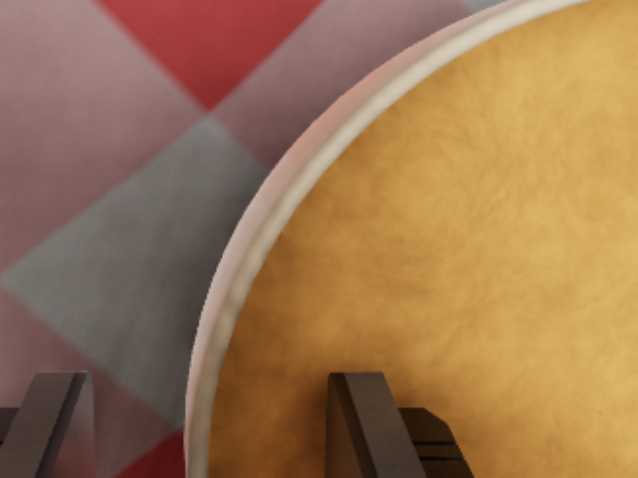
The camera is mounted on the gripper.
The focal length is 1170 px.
Prompt: Is it the case that the spot at (x=545, y=90) is closer to the camera than the spot at (x=79, y=301)? Yes or no?
Response: Yes.

Prompt: I'd like to know how much farther the spot at (x=108, y=272) is than the spot at (x=477, y=383) from where the camera is. Use millimeters. Tell me briefly.
Response: Around 27 mm deeper.

Prompt: From the viewpoint of this shot, is the spot at (x=133, y=18) under 100 mm away? Yes or no?
Response: No.

Prompt: How far into the scene is the spot at (x=553, y=199), counting from the camera? Use millimeters. Tell me briefly.
Response: Estimated at 157 mm.

Prompt: What depth would a depth sensor at the camera report for the spot at (x=38, y=119)? Use millimeters. Tell me briefly.
Response: Depth: 177 mm.

